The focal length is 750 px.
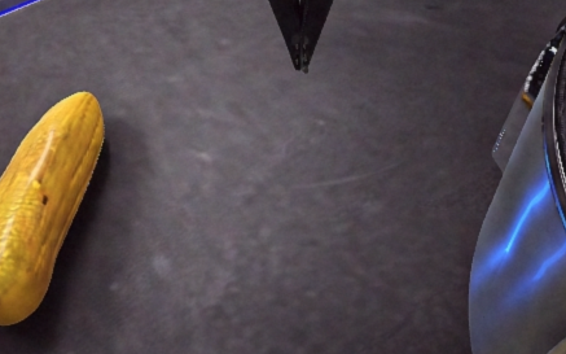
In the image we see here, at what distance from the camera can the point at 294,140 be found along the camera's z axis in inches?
15.38

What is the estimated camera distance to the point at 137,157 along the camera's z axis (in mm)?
387

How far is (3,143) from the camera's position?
396mm

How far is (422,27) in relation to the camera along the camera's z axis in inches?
17.34

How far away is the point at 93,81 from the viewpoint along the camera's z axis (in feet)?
1.386

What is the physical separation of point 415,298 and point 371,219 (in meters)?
0.044

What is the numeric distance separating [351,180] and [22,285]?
6.36 inches

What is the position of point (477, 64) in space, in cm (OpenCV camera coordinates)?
(10.7, -6.2, 42.1)

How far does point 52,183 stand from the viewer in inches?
13.19

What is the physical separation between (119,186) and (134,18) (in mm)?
129

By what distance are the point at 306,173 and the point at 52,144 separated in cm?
12.4

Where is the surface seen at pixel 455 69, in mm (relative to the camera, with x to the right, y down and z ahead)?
(95, -59, 419)

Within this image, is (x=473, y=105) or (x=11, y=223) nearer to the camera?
(x=11, y=223)

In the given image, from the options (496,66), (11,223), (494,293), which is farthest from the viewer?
(496,66)

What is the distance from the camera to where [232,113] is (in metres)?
0.404

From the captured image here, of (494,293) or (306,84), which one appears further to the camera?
(306,84)

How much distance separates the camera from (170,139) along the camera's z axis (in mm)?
394

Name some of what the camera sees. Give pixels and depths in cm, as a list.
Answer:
- yellow corn (53, 188): 33.5 cm
